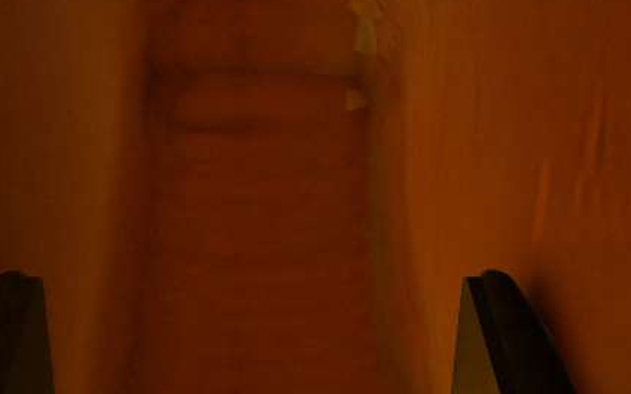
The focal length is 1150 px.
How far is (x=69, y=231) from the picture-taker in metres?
0.11

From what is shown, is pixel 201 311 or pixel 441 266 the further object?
pixel 201 311

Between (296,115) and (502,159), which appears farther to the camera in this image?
(296,115)

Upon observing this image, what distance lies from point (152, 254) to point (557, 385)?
0.290ft

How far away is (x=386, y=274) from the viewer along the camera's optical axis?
139 mm

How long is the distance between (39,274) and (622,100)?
0.05 meters

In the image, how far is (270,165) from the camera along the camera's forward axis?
0.16 m

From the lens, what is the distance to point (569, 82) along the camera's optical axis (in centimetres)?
6.7

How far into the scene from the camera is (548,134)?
71 millimetres

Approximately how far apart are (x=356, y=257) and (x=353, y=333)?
1.1 cm

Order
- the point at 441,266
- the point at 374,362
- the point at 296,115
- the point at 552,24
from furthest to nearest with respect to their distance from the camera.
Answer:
the point at 296,115 → the point at 374,362 → the point at 441,266 → the point at 552,24

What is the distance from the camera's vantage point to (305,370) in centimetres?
13.6

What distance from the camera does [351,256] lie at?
0.478 feet

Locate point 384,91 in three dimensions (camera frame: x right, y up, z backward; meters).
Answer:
(0.009, 0.014, -0.154)

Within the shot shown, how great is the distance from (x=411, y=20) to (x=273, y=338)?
0.04 m

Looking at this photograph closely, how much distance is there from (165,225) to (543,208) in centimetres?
8.5

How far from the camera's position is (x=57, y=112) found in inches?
3.98

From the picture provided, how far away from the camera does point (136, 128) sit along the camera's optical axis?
0.498 ft

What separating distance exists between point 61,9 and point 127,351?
47 mm

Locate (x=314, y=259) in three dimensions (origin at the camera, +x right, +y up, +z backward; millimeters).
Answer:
(0, -8, -147)

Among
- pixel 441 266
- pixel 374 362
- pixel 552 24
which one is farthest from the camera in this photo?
pixel 374 362

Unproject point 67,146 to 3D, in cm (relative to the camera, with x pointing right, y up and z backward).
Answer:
(-2.3, 0.5, -10.7)

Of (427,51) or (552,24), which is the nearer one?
(552,24)
